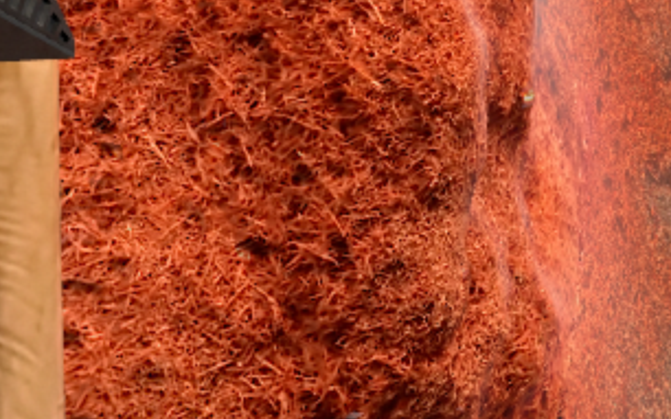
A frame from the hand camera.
the spot at x=435, y=338 z-depth (cm) ... 90.4
viewer distance to the spot at x=108, y=240 (cm) ... 86.3
the spot at x=356, y=23 compared to the spot at x=595, y=248, nearer ... spot at x=356, y=23
dist the spot at x=338, y=238 to the spot at x=229, y=354 (cm) ... 15.5
the spot at x=229, y=354 depth from viewpoint (cm) ... 87.9
